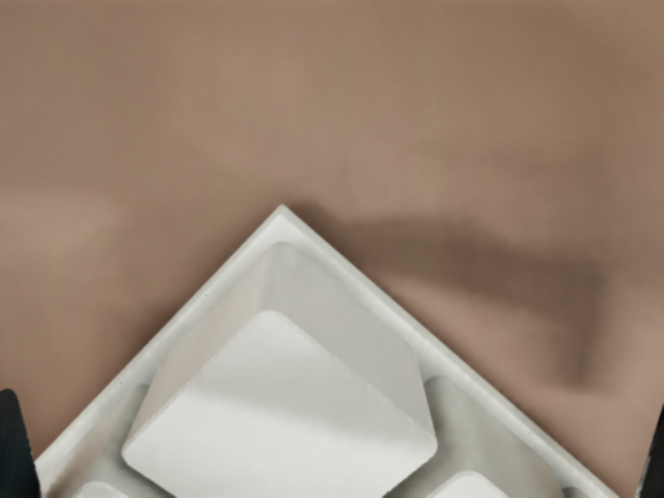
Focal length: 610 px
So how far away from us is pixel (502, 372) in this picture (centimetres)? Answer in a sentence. In camera coordinates, pixel (502, 372) has a depth of 9.9 centimetres.
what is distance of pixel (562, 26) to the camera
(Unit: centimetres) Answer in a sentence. The image puts pixel (562, 26) at a depth of 7.9 centimetres.
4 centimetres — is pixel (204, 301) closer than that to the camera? No.
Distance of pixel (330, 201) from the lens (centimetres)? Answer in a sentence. In this image, the depth of pixel (330, 201) is roughly 8.7 centimetres.
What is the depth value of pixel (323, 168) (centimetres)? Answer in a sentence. From the lens, pixel (323, 168) is about 8.5 centimetres away.
